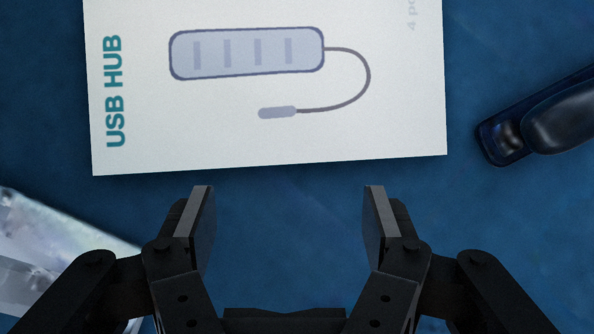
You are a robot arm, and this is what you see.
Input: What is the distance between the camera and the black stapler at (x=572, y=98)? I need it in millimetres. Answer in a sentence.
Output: The black stapler at (x=572, y=98) sits 230 mm from the camera.
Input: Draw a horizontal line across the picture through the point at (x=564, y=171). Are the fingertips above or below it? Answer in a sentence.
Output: The fingertips appear below the point at (x=564, y=171) in the picture.
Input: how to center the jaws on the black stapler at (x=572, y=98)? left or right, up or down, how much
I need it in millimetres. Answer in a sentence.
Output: For the TCP to aim directly at the black stapler at (x=572, y=98), the required in-plane correction is 135 mm right and 25 mm up.
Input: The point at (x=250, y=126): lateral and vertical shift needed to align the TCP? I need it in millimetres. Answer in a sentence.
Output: To face the point at (x=250, y=126) head-on, the hand should translate 22 mm left and 2 mm up.
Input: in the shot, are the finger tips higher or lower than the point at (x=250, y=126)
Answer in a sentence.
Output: In the shot, the finger tips appear lower than the point at (x=250, y=126).
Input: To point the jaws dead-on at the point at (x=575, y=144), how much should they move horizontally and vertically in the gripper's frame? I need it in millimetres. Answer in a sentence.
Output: The in-plane displacement between the gripper axis and the point at (x=575, y=144) amounts to 136 mm right and 5 mm up.
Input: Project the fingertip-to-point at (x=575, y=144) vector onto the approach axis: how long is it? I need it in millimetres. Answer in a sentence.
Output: In the pointing direction, the distance still to close between the jaws and the point at (x=575, y=144) is 51 mm.
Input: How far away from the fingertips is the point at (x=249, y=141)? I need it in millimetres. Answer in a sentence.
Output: The Euclidean distance from the gripper fingertips to the point at (x=249, y=141) is 83 mm.
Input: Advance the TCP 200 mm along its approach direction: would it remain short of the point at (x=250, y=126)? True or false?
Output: false
